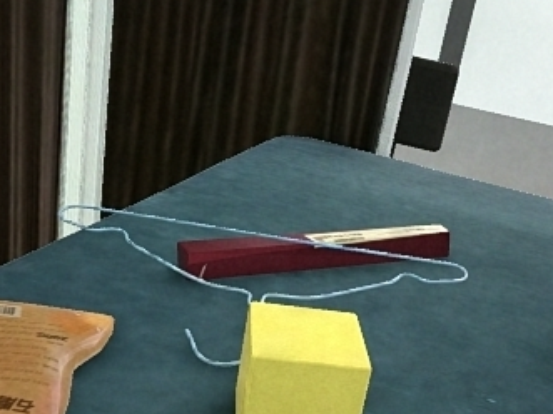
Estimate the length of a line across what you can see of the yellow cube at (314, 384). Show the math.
Real size ≈ 8.2 cm
Opposite edges: (239, 375), (365, 390)
Apparent size = √((365 - 239)² + (390 - 375)²) = 127 px
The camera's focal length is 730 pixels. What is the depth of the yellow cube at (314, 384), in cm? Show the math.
Depth = focal length × real size / apparent size = 730 × 8.2 / 127 = 47.1 cm
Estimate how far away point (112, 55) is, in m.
1.32
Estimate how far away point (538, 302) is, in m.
0.76
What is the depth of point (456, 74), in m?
1.63
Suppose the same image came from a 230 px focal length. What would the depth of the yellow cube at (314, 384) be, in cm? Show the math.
Depth = focal length × real size / apparent size = 230 × 8.2 / 127 = 14.9 cm
